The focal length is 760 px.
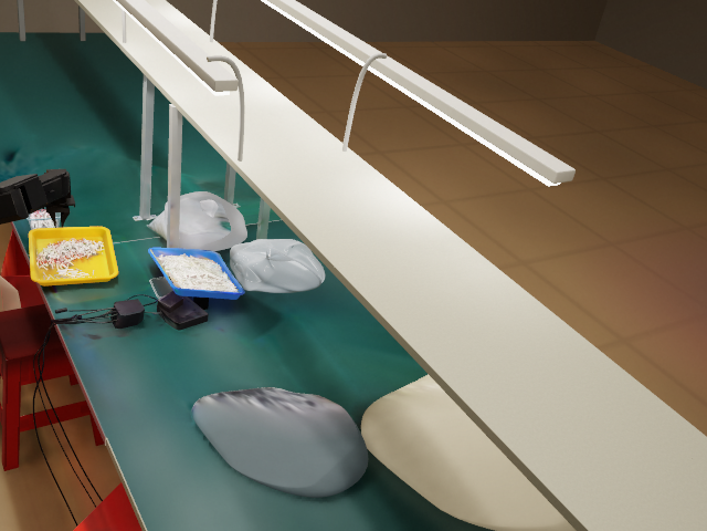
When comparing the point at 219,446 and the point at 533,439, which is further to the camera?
the point at 219,446

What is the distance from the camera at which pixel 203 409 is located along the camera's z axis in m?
2.007

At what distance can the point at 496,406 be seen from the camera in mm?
1349

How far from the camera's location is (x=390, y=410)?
2044mm

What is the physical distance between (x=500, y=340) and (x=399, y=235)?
0.422m

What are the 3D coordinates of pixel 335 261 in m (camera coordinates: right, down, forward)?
(-0.040, -0.009, 1.681)

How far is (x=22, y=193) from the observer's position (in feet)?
7.288

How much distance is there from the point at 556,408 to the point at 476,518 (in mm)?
573

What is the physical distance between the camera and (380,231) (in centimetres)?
183.2

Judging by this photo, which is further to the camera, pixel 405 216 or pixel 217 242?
pixel 217 242

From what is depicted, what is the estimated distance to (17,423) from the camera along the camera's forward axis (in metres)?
2.621

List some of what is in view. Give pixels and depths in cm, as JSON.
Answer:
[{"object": "black box", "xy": [182, 308], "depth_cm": 237.1}, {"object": "yellow tray", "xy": [108, 266], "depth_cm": 253.1}, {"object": "grey post", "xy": [177, 165], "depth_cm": 245.1}, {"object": "plastic bag", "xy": [273, 261], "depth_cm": 243.4}]

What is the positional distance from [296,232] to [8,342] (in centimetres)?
133.1

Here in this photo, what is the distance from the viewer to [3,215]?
2153 mm

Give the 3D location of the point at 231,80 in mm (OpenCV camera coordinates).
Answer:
(-284, -431, 1775)

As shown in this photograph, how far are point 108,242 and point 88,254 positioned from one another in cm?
8.0

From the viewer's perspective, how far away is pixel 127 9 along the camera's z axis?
7.232 feet

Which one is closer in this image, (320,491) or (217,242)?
(320,491)
